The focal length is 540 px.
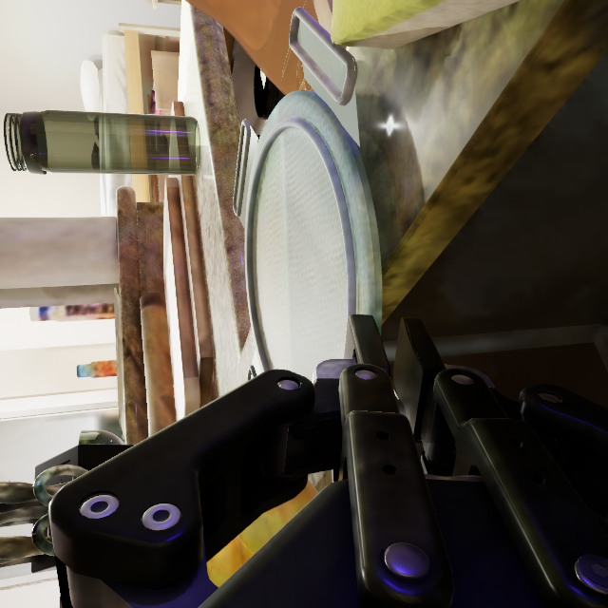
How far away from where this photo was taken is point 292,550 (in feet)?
0.255

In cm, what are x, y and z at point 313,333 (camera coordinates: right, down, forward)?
(0.4, 1.2, 21.4)

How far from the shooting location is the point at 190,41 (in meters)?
0.676

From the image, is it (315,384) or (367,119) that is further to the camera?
(367,119)

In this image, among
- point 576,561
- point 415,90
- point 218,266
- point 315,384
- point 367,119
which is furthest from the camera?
point 218,266

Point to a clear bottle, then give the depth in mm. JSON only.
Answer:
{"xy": [99, 153], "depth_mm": 594}

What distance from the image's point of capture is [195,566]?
0.261 ft

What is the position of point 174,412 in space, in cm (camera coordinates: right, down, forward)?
(-20.0, 16.8, 82.7)

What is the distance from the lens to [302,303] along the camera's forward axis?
0.733 ft

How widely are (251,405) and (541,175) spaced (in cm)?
10.6

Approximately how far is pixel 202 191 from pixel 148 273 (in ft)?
1.440

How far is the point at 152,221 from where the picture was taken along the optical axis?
3.573ft

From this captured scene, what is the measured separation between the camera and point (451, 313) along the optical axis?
0.232 meters

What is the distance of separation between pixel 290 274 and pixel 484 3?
0.140 metres

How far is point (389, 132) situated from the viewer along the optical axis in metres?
0.169

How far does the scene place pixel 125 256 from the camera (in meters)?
0.998

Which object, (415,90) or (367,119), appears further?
(367,119)

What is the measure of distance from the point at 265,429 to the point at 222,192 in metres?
0.449

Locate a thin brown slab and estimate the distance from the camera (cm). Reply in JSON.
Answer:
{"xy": [186, 379], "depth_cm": 62.7}
